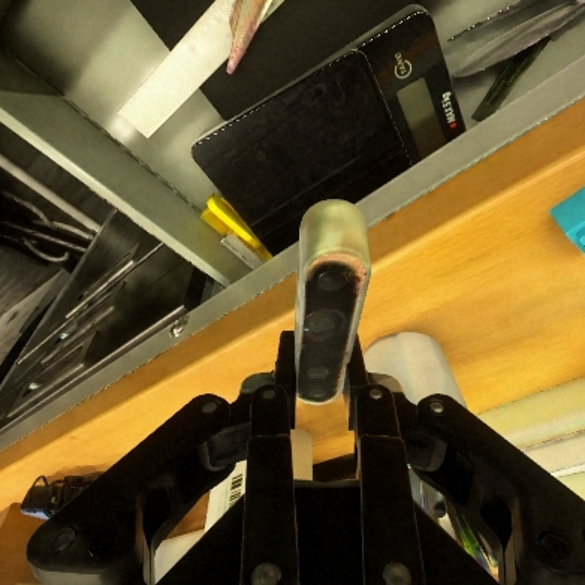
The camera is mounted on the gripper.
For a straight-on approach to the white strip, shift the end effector 9 cm to the left and 11 cm up.
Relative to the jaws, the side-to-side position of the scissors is 4 cm to the left.
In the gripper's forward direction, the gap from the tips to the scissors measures 14 cm.
